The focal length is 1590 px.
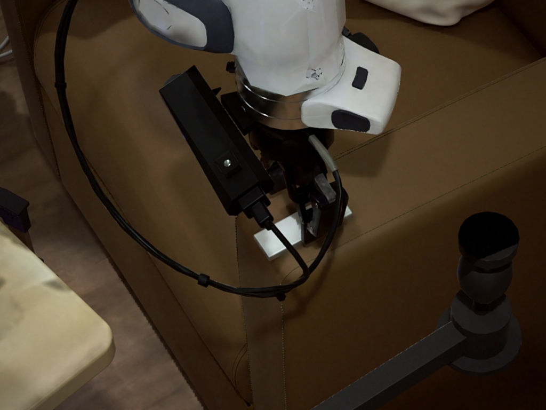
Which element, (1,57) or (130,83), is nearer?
(130,83)

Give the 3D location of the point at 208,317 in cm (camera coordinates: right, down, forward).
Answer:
(-7.1, 12.3, 174.7)

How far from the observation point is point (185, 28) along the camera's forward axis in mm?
1214

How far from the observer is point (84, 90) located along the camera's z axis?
1.913 m

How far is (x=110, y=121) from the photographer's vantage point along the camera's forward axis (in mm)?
1869

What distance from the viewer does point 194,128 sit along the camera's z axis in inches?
50.51

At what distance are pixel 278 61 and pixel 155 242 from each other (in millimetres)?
649

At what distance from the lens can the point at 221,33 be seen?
47.47 inches

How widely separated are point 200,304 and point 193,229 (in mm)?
84

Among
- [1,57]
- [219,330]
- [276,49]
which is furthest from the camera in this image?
[1,57]

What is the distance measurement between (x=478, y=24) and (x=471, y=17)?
1.4 centimetres

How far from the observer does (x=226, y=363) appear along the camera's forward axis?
1745 mm

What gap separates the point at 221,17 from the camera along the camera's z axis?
119.3cm

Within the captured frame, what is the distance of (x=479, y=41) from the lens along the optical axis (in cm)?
189.2

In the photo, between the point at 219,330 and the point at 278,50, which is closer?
the point at 278,50

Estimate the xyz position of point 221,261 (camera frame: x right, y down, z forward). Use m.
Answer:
(-0.056, 0.061, 1.733)

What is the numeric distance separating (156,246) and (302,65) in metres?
0.646

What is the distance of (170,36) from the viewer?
1.234 metres

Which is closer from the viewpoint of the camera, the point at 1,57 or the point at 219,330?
the point at 219,330

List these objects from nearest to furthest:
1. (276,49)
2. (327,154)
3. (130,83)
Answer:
(276,49), (327,154), (130,83)

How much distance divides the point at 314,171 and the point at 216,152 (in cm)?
10.7

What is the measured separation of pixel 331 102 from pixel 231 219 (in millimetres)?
516

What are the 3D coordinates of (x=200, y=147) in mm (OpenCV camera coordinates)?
(-58, -46, 1274)
